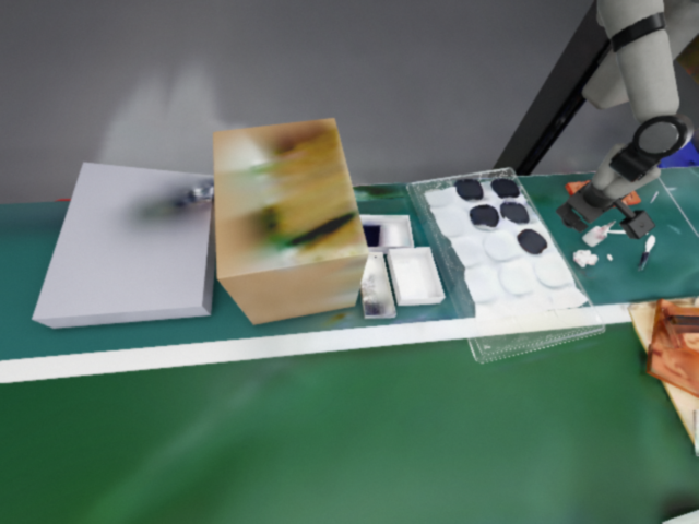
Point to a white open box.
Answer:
(421, 269)

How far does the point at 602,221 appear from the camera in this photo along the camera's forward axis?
958 mm

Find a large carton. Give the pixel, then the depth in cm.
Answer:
(283, 201), 57.6 cm

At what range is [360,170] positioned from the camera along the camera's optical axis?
6.633ft

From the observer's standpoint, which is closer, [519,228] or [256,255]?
[256,255]

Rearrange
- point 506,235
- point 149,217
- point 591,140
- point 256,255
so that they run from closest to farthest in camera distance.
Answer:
point 256,255, point 149,217, point 506,235, point 591,140

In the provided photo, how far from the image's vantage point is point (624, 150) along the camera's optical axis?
0.583m

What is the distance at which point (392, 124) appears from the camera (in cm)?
221.7

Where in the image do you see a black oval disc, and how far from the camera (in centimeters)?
[531,246], 88.8 centimeters

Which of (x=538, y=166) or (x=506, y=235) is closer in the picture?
(x=506, y=235)

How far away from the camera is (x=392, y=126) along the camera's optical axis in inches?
87.09

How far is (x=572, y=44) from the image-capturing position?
1.000 m

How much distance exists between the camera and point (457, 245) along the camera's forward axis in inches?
34.97

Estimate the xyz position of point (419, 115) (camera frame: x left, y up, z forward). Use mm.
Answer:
(-469, 979, 2275)

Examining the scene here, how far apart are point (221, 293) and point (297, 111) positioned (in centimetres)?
177.3

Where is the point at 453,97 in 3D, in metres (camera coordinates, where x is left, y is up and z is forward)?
(-0.726, 1.144, 2.376)

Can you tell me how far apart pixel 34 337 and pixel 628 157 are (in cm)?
120.6

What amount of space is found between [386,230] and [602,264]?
571mm

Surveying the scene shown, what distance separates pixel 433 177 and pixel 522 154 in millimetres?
747

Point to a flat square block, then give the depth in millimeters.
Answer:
[141, 241], 778 millimeters

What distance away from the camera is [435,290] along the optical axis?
2.721 ft
